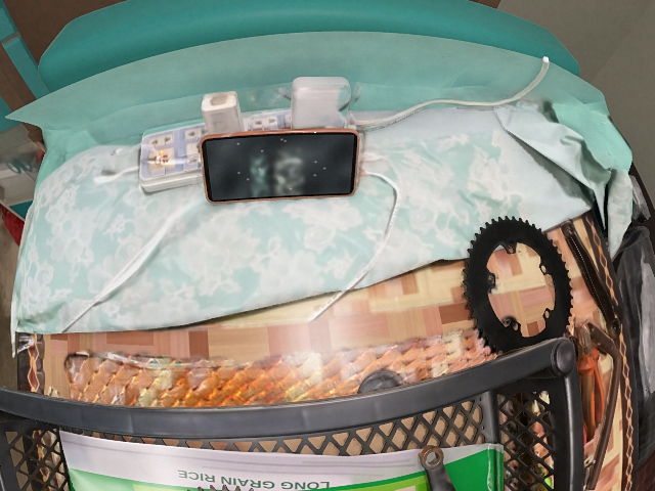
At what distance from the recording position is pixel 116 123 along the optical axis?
0.294 metres

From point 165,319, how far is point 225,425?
150 millimetres

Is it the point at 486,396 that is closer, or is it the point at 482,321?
the point at 486,396

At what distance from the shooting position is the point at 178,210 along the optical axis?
309 mm

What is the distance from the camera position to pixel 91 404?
142 millimetres

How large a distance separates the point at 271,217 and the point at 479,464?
1.106ft

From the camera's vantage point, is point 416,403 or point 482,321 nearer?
point 416,403

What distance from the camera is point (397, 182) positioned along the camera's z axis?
340 millimetres

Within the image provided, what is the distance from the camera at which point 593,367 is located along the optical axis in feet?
0.842

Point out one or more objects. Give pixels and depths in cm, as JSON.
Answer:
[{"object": "phone", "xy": [244, 163], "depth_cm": 29.4}, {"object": "large white charger", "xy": [326, 92], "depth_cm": 25.4}, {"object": "small white charger", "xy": [215, 120], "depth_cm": 26.7}, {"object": "black chainring", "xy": [549, 258], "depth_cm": 33.6}, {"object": "black plastic crate", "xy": [543, 364], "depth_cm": 18.1}]

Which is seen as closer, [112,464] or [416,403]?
[416,403]

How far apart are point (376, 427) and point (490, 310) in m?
0.173

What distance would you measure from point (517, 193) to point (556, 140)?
0.399 feet

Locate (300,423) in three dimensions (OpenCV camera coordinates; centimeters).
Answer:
(-1.6, 10.2, 15.7)

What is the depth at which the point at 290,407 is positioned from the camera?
16.0cm

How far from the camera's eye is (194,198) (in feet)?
1.040

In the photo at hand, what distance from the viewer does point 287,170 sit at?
0.306 m

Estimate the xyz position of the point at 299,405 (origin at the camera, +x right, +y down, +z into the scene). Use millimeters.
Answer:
(-16, 92, 161)
